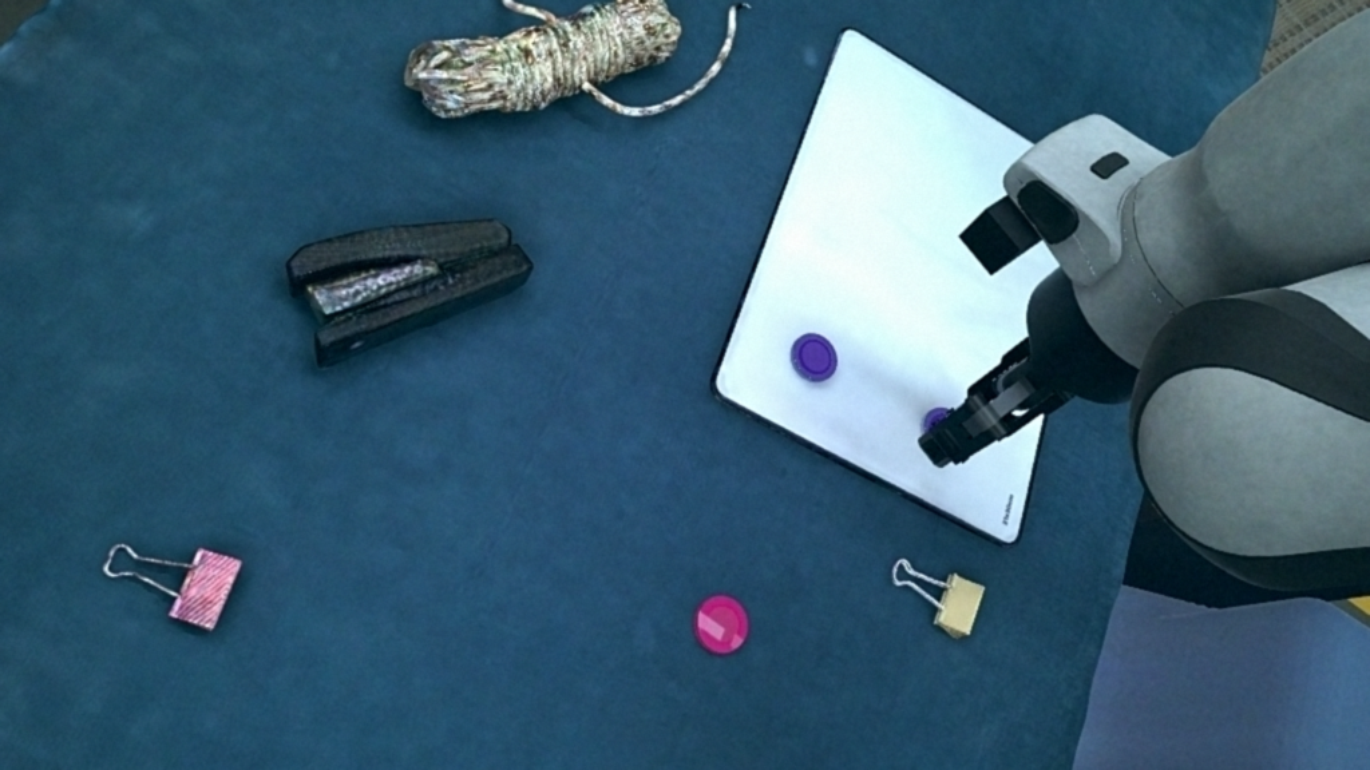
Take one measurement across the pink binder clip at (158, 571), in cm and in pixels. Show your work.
True span: about 5.6 cm
Edges: (108, 553), (227, 596)
Span in pixels = sqrt((227 - 108)^2 + (596 - 553)^2) = 127 px
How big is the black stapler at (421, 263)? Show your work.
True span: about 11.1 cm
Edges: (311, 308), (508, 228)
Span in pixels = sqrt((508 - 311)^2 + (308 - 228)^2) = 213 px
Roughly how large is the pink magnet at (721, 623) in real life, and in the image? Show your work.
True span: about 3.1 cm
Edges: (721, 596), (721, 653)
Span in pixels = 653 - 596 = 57 px
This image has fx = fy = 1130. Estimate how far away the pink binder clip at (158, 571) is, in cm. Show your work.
Depth = focal length * true span / span in pixels = 1130 * 5.6 / 127 = 49.8 cm
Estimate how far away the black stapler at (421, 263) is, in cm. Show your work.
Depth = focal length * true span / span in pixels = 1130 * 11.1 / 213 = 58.9 cm
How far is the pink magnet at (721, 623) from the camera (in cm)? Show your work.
Depth = focal length * true span / span in pixels = 1130 * 3.1 / 57 = 61.5 cm
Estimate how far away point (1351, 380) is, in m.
0.34
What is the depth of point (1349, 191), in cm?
39.8
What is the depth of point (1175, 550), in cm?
103.3
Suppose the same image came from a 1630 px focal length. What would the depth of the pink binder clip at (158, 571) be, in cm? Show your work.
Depth = focal length * true span / span in pixels = 1630 * 5.6 / 127 = 71.9 cm
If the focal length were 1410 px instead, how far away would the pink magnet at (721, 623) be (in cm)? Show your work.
Depth = focal length * true span / span in pixels = 1410 * 3.1 / 57 = 76.7 cm
